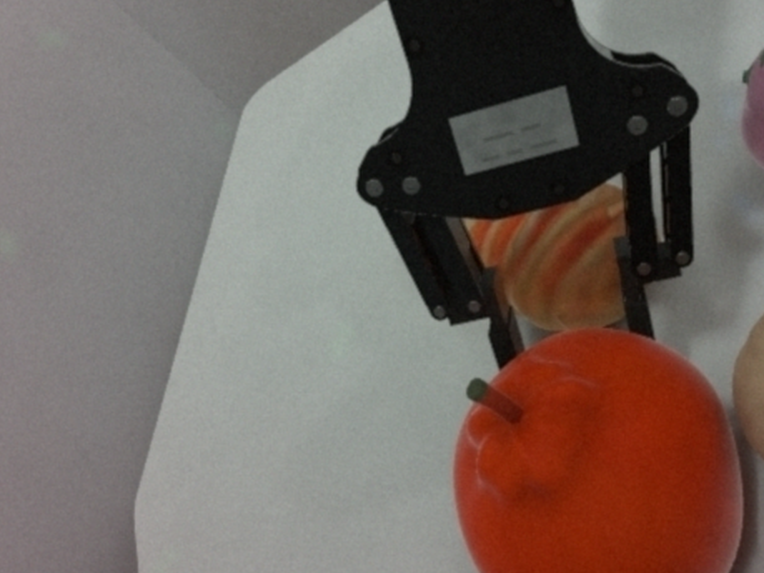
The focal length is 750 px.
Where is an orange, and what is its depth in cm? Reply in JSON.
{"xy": [605, 487], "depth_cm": 17.2}
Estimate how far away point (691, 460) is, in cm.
17.7
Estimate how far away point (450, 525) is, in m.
0.272
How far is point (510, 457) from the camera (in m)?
0.174
